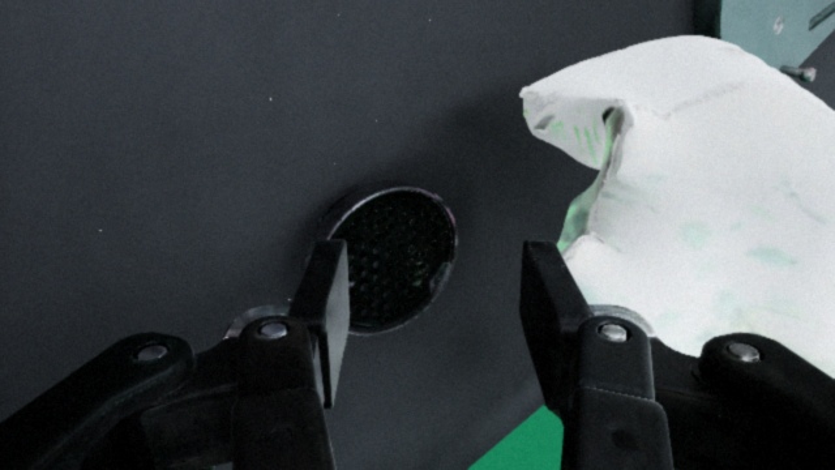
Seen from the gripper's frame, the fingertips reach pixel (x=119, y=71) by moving 13 centimetres left, 4 centimetres up and 11 centimetres forward.
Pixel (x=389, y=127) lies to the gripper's left.
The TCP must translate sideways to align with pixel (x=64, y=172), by 15 centimetres left.
